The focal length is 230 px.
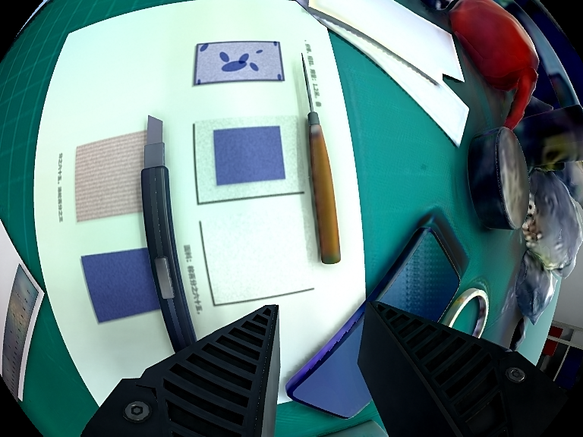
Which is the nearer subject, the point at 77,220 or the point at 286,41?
the point at 77,220

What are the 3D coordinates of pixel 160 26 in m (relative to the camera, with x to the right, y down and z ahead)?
(-0.090, -0.132, 0.098)

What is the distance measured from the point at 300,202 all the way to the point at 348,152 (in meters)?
0.04

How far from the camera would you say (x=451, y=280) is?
15.0 centimetres

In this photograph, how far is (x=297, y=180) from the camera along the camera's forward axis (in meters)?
0.12

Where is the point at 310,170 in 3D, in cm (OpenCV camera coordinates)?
(1.0, -2.7, 12.6)

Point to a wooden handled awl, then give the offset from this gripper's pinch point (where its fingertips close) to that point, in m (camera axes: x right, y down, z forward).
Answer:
(328, 249), offset (0.009, -0.024, 0.049)

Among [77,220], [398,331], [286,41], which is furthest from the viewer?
[286,41]

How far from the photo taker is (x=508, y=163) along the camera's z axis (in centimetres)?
13.9

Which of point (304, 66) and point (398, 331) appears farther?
point (304, 66)

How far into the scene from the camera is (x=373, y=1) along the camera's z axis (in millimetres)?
138

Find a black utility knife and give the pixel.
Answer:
[157, 186]

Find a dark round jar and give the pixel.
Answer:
(493, 205)

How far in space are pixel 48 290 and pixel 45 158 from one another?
84 mm

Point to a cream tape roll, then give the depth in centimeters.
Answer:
(458, 306), 15.7 centimeters

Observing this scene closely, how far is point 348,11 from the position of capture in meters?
0.13

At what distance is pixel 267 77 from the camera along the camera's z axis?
11.9cm

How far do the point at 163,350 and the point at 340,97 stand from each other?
0.630 feet

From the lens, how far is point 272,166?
121 mm

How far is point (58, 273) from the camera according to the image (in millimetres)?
84

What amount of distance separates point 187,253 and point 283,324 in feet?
0.22
